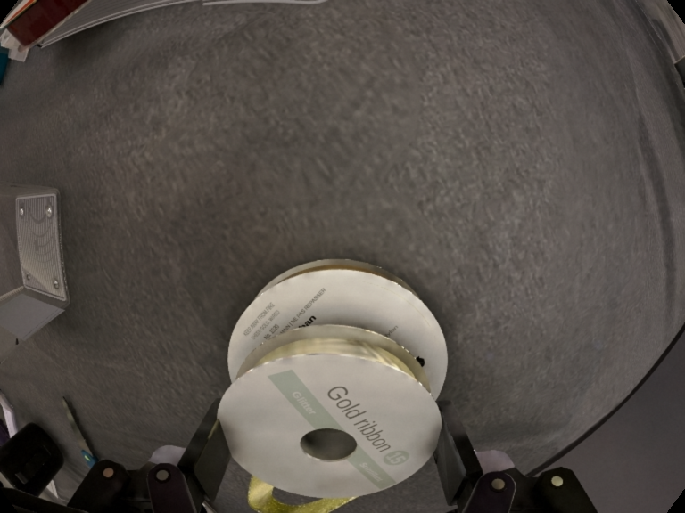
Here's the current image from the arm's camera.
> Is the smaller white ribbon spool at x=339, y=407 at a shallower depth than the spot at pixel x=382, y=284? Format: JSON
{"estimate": true}
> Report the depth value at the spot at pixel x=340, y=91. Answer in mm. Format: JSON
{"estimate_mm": 112}
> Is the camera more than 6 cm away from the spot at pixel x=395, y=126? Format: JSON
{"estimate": true}
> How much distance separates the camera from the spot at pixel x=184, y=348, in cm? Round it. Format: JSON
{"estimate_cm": 14}
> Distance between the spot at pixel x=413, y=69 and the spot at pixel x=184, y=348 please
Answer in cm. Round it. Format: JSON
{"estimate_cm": 19}
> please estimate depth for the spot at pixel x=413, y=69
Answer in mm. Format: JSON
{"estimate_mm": 109}
